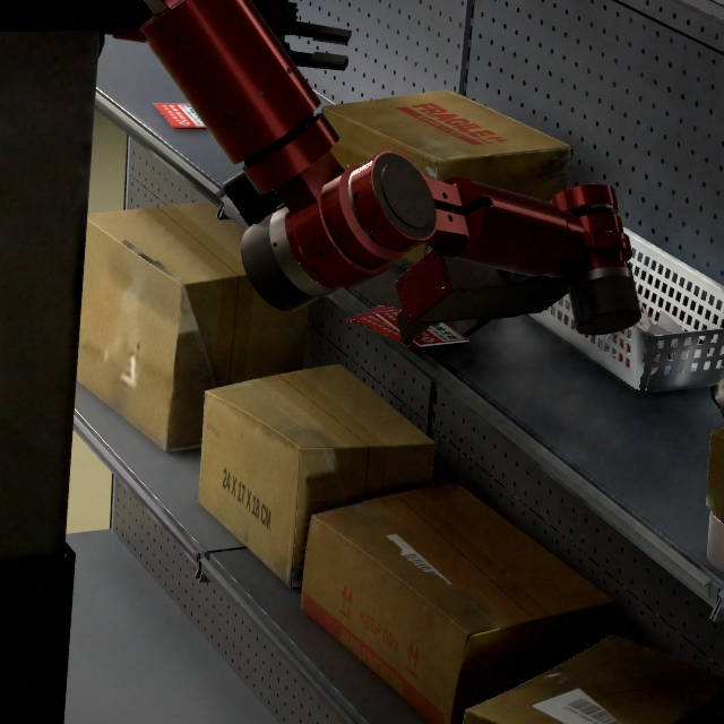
3D distance between pixel column 252, row 361 and the sticker @ column 381, row 327 = 0.8 metres
nearer the camera, pixel column 252, row 361 or the sticker @ column 381, row 327 = the sticker @ column 381, row 327
the white plastic basket @ column 643, row 344 z-depth = 2.4 metres
